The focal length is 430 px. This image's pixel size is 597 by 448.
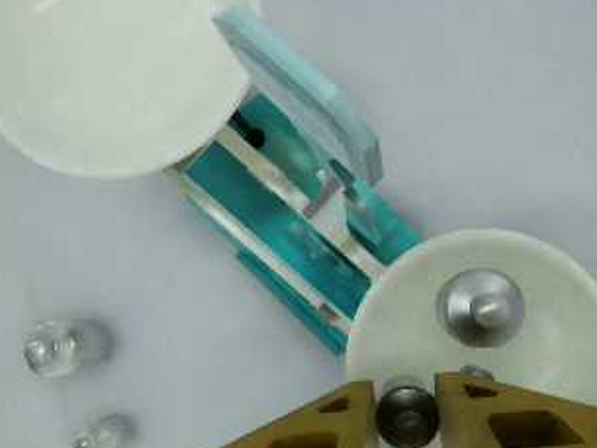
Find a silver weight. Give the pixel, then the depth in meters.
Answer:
(81,345), 0.194 meters

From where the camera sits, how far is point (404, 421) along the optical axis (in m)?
0.08

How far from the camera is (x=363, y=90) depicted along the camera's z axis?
20.7 centimetres

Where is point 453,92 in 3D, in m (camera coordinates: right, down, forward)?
(0.073, -0.059, 0.198)

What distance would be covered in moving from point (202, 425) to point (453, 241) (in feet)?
0.49

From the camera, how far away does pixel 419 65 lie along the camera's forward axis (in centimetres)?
20.3

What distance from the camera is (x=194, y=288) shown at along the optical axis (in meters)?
0.21

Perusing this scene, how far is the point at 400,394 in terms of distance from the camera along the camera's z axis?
84mm

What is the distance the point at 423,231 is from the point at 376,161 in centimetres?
13.7

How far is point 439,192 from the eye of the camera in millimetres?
191

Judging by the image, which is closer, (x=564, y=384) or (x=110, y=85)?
(x=564, y=384)

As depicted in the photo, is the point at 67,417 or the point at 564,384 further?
the point at 67,417

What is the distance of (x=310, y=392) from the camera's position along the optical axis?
0.620 ft

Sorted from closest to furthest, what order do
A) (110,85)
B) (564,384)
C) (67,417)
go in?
1. (564,384)
2. (110,85)
3. (67,417)

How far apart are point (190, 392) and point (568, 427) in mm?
177

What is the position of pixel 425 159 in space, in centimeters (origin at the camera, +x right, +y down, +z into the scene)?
(6.0, -2.9, 19.5)

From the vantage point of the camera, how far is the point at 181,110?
0.12 metres

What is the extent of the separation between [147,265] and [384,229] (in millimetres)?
113
